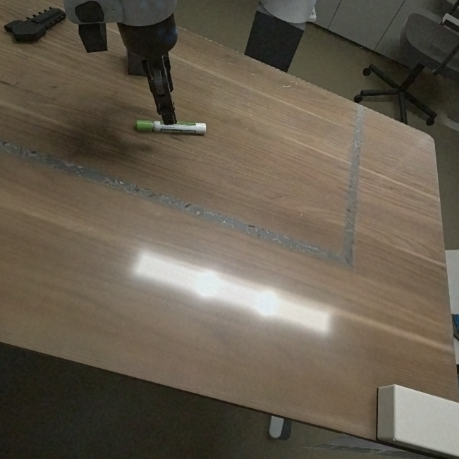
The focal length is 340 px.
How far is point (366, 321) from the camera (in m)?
0.57
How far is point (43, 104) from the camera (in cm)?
57.8
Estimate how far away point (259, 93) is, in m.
0.76
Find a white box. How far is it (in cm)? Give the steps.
Pixel: (456, 429)
Edges: (421, 451), (435, 395)
Span in pixels = √((435 - 421)² + (451 - 395)²) = 58 px
Actual span ≈ 7.7 cm
Depth = focal length · actual span / span in pixels = 340 · 7.7 / 58 = 45.1 cm
